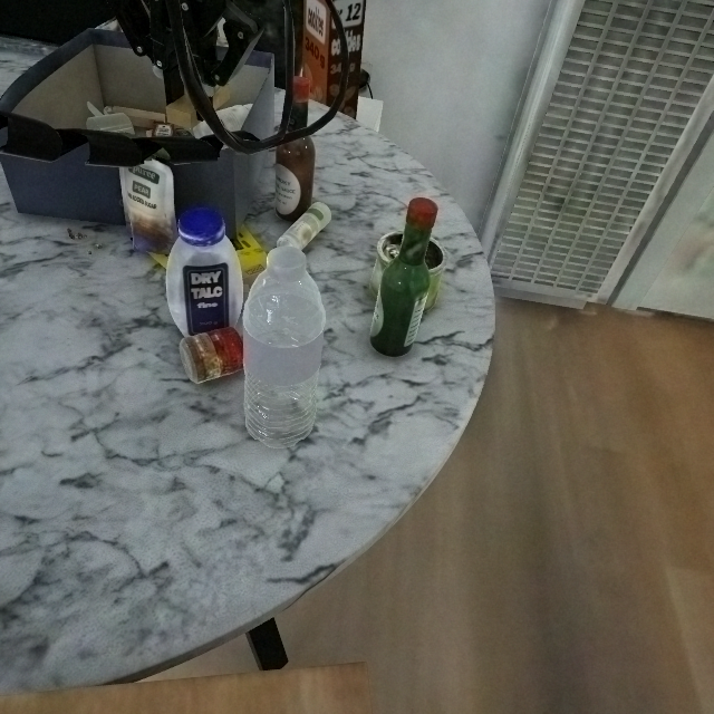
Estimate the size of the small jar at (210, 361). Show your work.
True size ≈ 4.4 cm
Edges: (202, 333), (215, 378)
Apparent size = √((215 − 202)² + (378 − 333)²) = 47 px
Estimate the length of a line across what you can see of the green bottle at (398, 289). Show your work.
True size ≈ 4.8 cm
Edges: (379, 285), (427, 296)
Apparent size = √((427 − 379)² + (296 − 285)²) = 49 px
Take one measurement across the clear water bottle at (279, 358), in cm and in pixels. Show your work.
True size ≈ 6.1 cm
Edges: (243, 357), (320, 361)
Apparent size = √((320 − 243)² + (361 − 357)²) = 77 px
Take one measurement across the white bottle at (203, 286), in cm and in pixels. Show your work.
True size ≈ 7.2 cm
Edges: (166, 287), (243, 285)
Apparent size = √((243 − 166)² + (287 − 285)²) = 77 px
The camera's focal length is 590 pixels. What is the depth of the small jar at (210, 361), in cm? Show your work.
Distance from the camera = focal length × true size ÷ apparent size = 590 × 4.4 ÷ 47 = 55.2 cm
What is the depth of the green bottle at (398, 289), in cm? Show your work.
Distance from the camera = focal length × true size ÷ apparent size = 590 × 4.8 ÷ 49 = 57.8 cm
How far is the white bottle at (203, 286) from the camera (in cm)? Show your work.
Distance from the camera = focal length × true size ÷ apparent size = 590 × 7.2 ÷ 77 = 55.2 cm
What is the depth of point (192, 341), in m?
0.549
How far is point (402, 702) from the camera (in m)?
1.075
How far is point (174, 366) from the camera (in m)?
0.586
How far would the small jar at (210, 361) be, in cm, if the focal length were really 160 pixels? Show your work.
Distance from the camera = focal length × true size ÷ apparent size = 160 × 4.4 ÷ 47 = 15.0 cm
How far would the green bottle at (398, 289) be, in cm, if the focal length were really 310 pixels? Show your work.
Distance from the camera = focal length × true size ÷ apparent size = 310 × 4.8 ÷ 49 = 30.4 cm
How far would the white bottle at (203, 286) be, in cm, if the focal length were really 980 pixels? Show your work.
Distance from the camera = focal length × true size ÷ apparent size = 980 × 7.2 ÷ 77 = 91.6 cm
